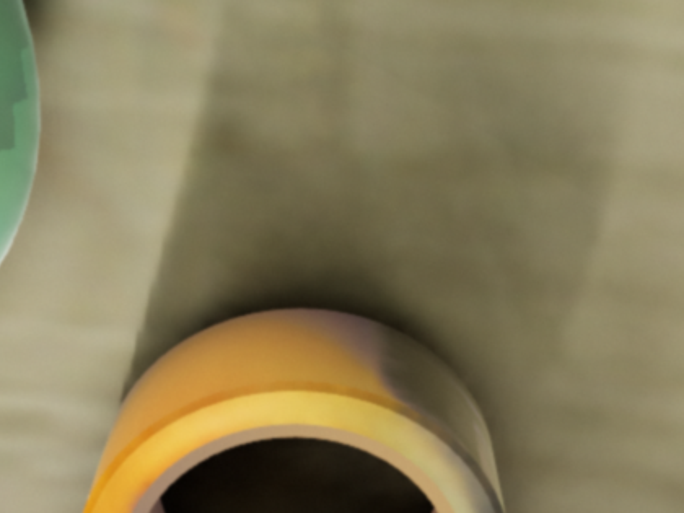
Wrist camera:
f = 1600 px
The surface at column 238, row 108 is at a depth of 18.2 cm.
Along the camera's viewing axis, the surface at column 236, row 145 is 18.3 cm out.
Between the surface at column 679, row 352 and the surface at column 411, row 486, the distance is 3.6 cm.
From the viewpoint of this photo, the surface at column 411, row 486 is 19.7 cm away.
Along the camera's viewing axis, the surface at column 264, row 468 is 19.6 cm out.
